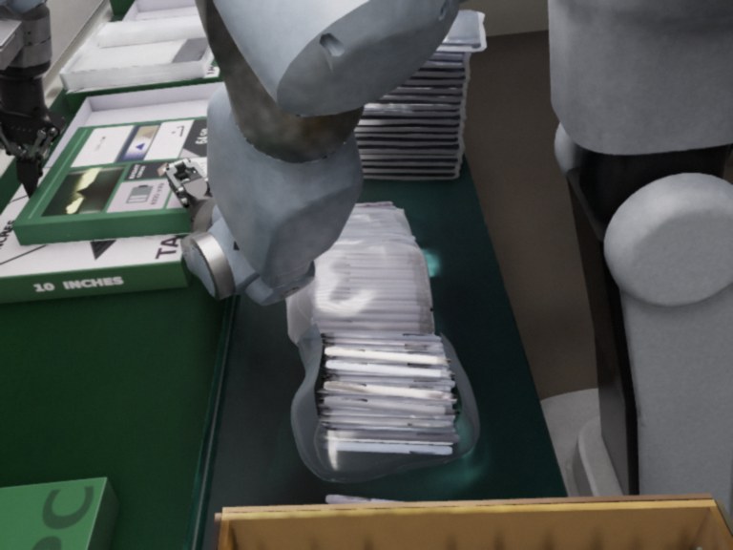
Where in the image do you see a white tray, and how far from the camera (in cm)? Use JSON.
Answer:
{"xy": [100, 36], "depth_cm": 147.1}

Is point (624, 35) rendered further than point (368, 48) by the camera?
Yes

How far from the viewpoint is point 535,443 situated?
2.316ft

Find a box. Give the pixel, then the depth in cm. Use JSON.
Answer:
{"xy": [78, 95], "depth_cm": 132.9}

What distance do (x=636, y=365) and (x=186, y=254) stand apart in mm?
518

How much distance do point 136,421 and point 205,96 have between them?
2.472 ft

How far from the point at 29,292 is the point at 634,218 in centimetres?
68.6

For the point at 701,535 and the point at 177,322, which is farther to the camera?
the point at 177,322

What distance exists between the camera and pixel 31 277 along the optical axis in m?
0.889

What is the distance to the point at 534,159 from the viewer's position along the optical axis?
101.11 inches

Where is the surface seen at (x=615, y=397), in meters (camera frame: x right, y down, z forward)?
(0.329, 0.162, 1.003)

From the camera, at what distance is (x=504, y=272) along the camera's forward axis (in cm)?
209.5

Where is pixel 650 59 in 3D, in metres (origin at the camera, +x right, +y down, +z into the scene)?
(0.245, -0.186, 0.654)

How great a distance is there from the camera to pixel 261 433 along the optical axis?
71.0cm

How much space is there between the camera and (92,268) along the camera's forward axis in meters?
0.886

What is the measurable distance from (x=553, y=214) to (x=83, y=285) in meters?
1.677

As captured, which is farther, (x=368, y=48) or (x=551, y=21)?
(x=551, y=21)

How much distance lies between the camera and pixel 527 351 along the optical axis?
6.034ft

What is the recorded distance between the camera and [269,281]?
1.986 feet
